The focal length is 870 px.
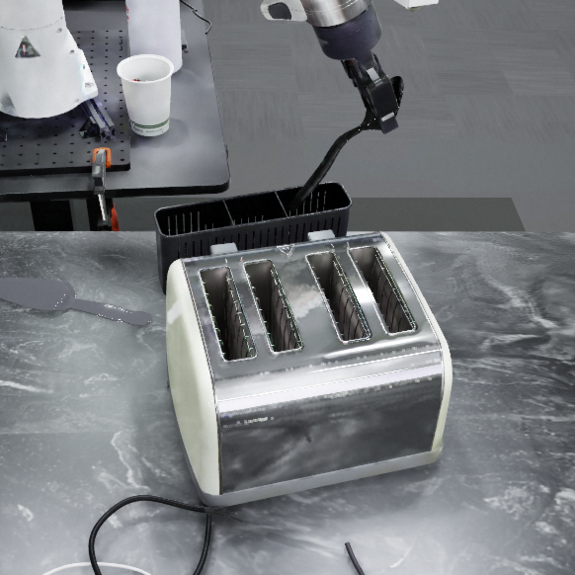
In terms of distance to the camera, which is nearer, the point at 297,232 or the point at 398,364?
the point at 398,364

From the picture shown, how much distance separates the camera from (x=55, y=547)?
0.90m

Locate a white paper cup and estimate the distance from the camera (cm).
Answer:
(149,107), 137.9 cm

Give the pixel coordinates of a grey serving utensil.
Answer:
(50,299)

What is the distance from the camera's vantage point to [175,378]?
0.97 m

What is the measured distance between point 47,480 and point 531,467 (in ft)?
1.77

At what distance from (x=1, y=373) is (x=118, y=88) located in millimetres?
634

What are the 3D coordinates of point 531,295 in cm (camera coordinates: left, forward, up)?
(-34.1, 120.7, -1.2)

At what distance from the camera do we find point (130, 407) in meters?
1.03

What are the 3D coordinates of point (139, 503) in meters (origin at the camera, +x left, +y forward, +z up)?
(0.157, 0.937, -0.230)

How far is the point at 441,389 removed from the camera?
0.90 meters

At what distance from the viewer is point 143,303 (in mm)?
1159

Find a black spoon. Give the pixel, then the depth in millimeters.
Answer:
(319,172), 1145 millimeters

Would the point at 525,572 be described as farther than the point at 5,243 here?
No

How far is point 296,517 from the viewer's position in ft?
3.06

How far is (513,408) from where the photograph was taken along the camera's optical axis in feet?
3.47

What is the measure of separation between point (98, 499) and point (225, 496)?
0.14 meters

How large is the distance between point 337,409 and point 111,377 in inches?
12.64

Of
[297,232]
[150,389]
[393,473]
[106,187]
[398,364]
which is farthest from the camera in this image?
[106,187]

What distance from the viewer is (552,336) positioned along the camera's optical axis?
3.776 feet
